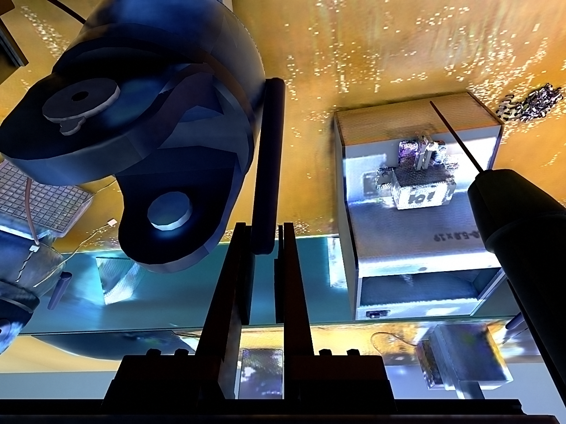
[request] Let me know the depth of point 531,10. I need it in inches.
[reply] Looks like 8.1 inches.
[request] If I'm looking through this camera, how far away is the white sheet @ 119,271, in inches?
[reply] Maybe 19.5 inches.
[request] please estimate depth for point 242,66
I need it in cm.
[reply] Somewhere near 14.6 centimetres.
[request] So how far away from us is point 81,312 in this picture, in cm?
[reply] 65.9 centimetres.
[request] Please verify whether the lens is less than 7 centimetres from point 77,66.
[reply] no
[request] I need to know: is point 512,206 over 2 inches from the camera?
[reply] yes
